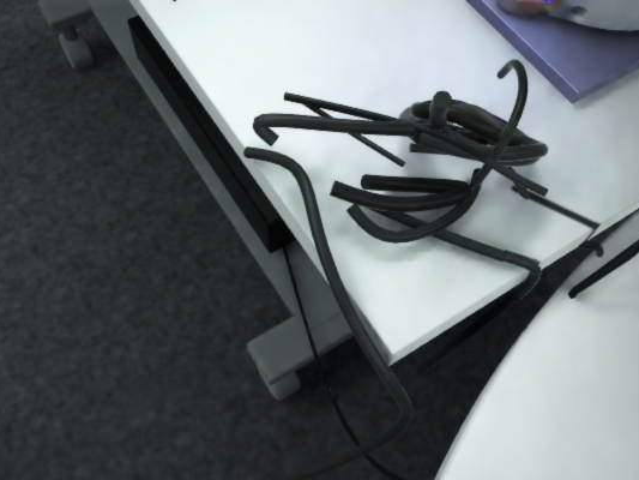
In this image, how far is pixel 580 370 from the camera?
37.4cm

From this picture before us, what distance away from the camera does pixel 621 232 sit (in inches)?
16.55

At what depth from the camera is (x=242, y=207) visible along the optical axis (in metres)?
1.03

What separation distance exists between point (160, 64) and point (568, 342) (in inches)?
34.99

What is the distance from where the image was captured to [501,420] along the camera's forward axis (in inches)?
14.09

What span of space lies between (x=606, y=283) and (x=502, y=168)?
12.0 centimetres

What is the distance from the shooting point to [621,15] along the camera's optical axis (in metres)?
0.43

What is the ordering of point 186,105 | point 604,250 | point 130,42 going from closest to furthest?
point 604,250, point 186,105, point 130,42

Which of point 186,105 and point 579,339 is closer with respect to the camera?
point 579,339

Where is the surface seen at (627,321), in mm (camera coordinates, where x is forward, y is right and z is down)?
(390, 185, 48)

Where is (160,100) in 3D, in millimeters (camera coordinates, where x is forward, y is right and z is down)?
(1164, -288, -252)

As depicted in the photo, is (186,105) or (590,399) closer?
(590,399)

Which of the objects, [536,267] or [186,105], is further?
[186,105]

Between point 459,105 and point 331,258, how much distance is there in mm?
145

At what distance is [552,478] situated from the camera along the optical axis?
34.4 centimetres

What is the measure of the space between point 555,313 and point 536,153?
0.332 feet

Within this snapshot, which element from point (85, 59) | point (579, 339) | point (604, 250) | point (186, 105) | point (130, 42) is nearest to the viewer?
point (579, 339)

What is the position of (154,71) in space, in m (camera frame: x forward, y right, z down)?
(1.133, -0.290, -0.296)

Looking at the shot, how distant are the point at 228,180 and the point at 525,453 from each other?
0.76m

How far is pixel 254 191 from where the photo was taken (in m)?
0.97

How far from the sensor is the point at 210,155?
1.06m

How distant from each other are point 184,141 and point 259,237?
0.24 metres

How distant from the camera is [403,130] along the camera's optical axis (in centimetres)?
34.9
